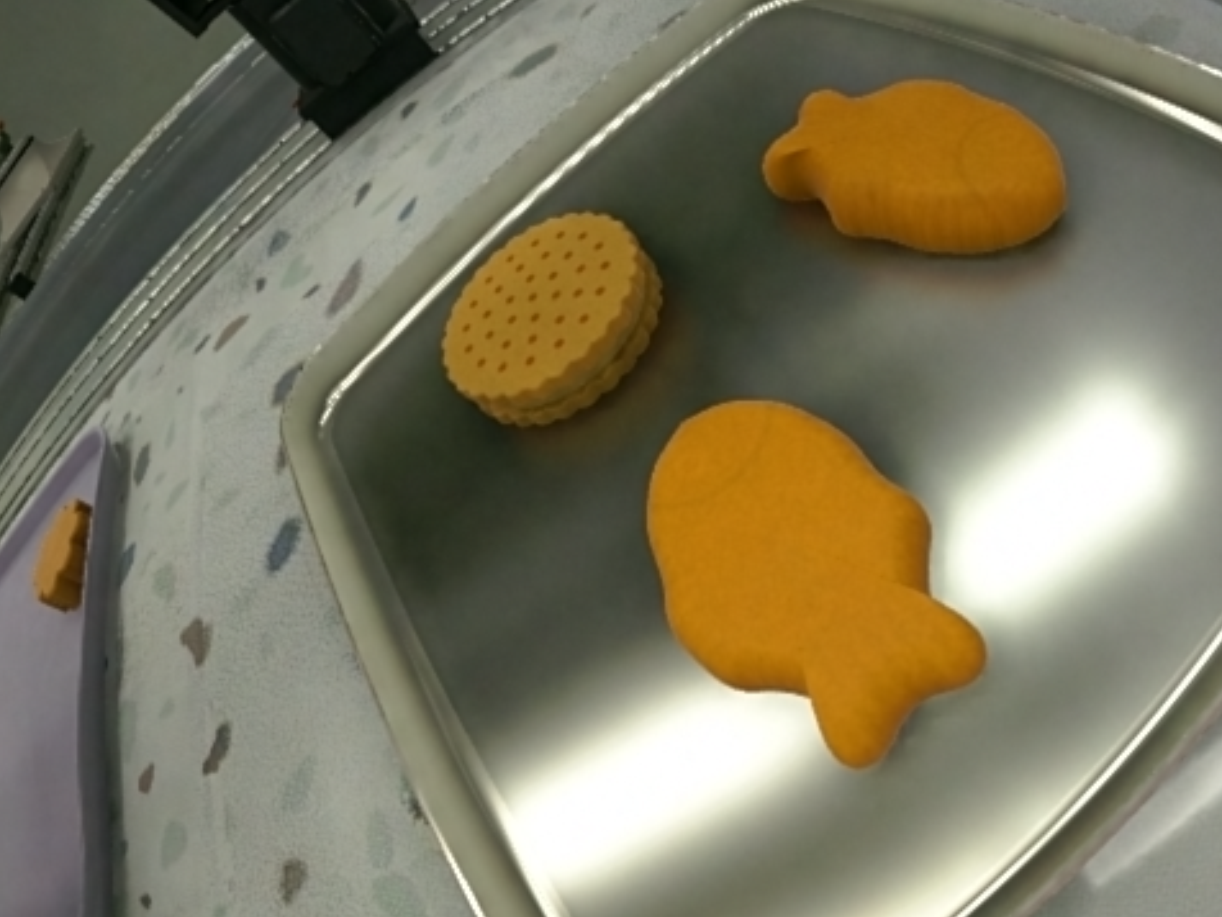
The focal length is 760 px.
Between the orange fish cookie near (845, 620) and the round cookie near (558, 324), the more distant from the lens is the round cookie.
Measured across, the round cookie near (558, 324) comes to 43 mm.
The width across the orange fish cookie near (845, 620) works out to 34 mm.
